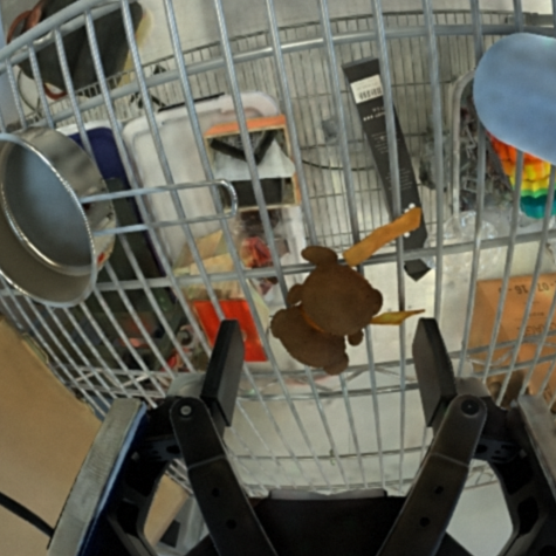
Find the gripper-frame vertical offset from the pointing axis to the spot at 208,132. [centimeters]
Down: 2.7 cm.

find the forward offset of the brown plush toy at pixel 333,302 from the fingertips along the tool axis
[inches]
~0.5 in.

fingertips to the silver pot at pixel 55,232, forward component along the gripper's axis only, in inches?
~1.4 in.

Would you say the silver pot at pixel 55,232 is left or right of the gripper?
Left.

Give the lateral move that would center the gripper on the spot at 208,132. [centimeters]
Left: 17.8 cm.

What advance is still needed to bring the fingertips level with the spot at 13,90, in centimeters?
~4.0 cm.

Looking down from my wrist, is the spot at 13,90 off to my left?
Yes.

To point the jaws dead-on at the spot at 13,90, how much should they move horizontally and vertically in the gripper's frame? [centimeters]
Left: 16.2 cm, then up: 10.3 cm.

